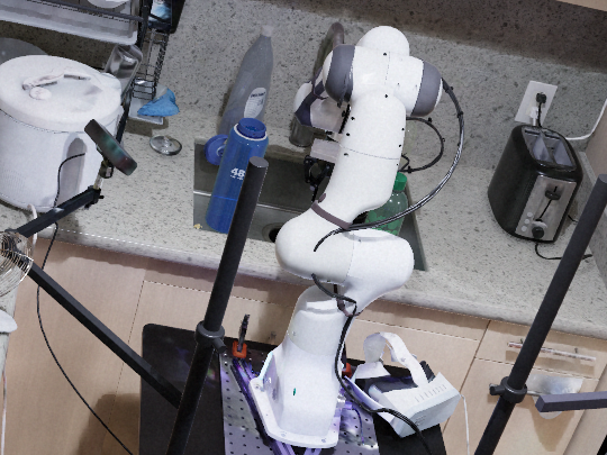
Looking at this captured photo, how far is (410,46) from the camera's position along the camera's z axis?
3313mm

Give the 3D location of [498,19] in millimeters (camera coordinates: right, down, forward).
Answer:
(459, -490, 3289)

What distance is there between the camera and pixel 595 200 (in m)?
2.092

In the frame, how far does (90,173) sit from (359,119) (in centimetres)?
66.2

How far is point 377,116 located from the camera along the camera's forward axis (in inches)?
95.61

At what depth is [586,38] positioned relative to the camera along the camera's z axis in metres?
3.331

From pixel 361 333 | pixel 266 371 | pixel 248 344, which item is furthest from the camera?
pixel 361 333

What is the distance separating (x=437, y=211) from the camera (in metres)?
3.274

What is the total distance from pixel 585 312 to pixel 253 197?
1.276 m

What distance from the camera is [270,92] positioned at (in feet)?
11.018

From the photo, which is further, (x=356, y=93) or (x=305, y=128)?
(x=305, y=128)

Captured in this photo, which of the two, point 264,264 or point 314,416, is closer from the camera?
point 314,416

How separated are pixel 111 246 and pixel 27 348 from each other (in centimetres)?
35.2

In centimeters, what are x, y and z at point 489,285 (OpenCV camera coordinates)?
(40.7, 12.8, 306.2)

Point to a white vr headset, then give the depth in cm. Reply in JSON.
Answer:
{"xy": [426, 399], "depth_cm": 271.4}

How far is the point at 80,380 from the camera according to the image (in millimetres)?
3075

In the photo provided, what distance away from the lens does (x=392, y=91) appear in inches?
97.94

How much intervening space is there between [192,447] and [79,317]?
0.356 meters
